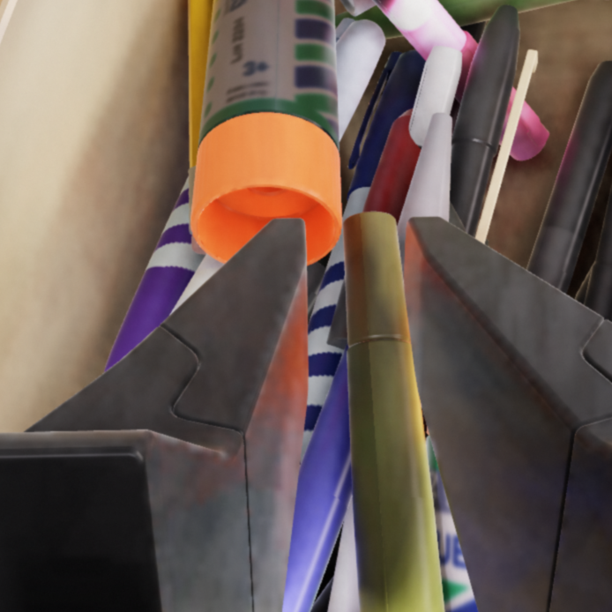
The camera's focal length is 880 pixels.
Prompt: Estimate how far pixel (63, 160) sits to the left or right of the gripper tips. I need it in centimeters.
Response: 4.9 centimeters left

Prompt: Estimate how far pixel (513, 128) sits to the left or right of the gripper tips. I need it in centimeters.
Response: 3.6 centimeters right

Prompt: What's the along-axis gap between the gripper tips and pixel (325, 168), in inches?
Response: 1.6 inches

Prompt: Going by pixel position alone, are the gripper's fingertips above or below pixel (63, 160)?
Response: below

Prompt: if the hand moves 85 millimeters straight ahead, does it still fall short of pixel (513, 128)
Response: no

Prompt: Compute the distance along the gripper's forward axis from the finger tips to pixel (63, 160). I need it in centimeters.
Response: 4.9 centimeters

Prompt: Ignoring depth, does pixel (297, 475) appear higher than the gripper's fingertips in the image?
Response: no

